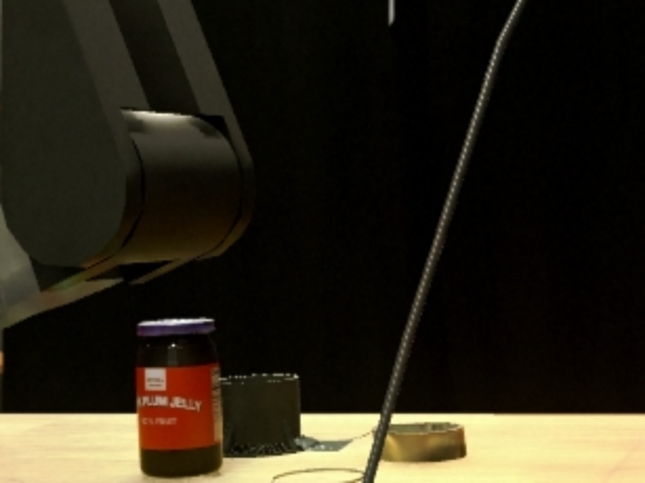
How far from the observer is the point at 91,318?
1988 millimetres

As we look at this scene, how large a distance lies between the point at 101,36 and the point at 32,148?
0.05 m

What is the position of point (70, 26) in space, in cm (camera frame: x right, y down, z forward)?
(-9.5, -8.2, 54.4)

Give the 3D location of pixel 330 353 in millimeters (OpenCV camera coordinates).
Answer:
(11, 145, 1830)

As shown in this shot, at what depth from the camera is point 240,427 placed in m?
1.32

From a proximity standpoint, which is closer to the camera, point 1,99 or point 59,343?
point 1,99

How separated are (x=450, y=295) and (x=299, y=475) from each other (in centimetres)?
69.9

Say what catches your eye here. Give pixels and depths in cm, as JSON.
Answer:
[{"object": "black round holder", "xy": [257, 425], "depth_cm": 131.4}, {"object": "dark jar", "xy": [190, 437], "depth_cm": 120.0}]

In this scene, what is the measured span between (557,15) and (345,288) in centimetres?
43.6

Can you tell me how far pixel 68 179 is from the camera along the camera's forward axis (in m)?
0.55

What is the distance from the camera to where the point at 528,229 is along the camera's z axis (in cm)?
176.5

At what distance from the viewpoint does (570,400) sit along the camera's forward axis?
1.75 metres

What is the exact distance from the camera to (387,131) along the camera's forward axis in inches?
69.25

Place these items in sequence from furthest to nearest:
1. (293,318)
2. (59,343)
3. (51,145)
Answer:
(59,343)
(293,318)
(51,145)

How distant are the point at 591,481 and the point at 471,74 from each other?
2.698ft

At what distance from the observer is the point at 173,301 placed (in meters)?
1.95

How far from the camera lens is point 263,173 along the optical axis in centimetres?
187.8
